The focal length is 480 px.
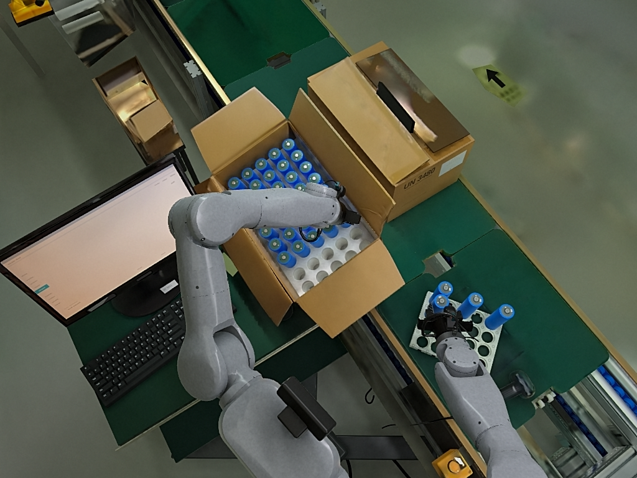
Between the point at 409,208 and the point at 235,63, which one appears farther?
the point at 235,63

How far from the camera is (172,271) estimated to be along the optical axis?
1532 mm

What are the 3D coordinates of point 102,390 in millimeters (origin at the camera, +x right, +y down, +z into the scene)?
(-616, 433, 1377)

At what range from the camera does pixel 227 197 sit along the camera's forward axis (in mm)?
928

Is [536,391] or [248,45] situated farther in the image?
[248,45]

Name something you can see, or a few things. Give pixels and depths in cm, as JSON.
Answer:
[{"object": "black keyboard", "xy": [149, 344], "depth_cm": 143.4}, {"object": "blue cylindrical battery", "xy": [497, 315], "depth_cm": 130.9}, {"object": "open brown cardboard box", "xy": [350, 287], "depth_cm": 125.5}, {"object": "monitor", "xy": [82, 260], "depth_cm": 128.2}]

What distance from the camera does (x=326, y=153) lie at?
1337 millimetres

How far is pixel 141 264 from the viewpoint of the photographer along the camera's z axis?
139.6 cm

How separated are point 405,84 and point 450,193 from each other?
15.23 inches

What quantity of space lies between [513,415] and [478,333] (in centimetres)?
23.7

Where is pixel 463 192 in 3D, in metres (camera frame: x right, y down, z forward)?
(0.487, -0.155, 1.615)

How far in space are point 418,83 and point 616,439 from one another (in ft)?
4.46

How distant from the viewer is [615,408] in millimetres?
1386

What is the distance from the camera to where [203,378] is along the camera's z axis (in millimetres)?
895

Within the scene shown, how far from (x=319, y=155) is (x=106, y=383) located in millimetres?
897

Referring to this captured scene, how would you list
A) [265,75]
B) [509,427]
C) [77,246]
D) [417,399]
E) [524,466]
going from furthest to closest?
[265,75]
[417,399]
[77,246]
[509,427]
[524,466]

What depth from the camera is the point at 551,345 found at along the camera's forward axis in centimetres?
140.1

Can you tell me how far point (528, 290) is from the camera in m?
1.47
